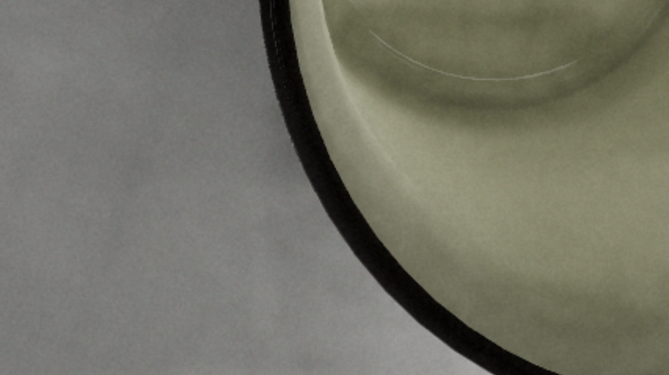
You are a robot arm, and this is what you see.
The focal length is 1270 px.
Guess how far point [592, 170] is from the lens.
16.6 cm
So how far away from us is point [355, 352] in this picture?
23.8 cm
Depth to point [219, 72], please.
23.6 cm
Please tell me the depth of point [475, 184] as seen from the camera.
15.4 cm
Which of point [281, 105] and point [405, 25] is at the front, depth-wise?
Point [281, 105]
